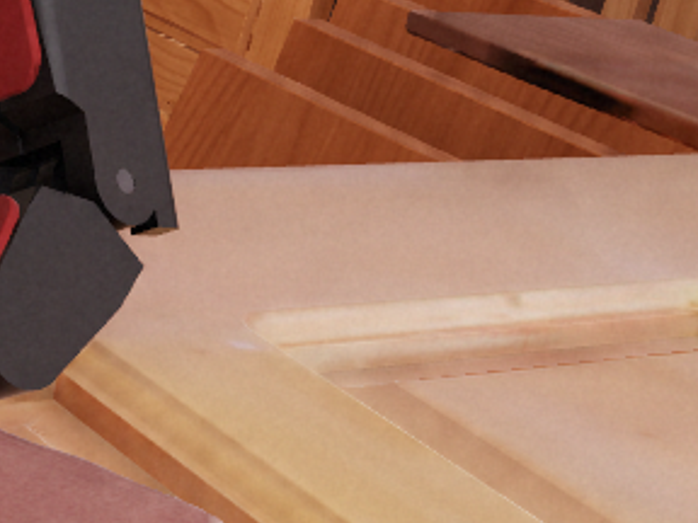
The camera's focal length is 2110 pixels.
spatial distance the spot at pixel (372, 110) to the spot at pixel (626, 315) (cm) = 160.7
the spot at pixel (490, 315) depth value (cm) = 68.8
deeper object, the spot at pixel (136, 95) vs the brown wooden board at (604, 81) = brown wooden board at (604, 81)
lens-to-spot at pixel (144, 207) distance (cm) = 48.8
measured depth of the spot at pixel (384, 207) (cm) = 76.5
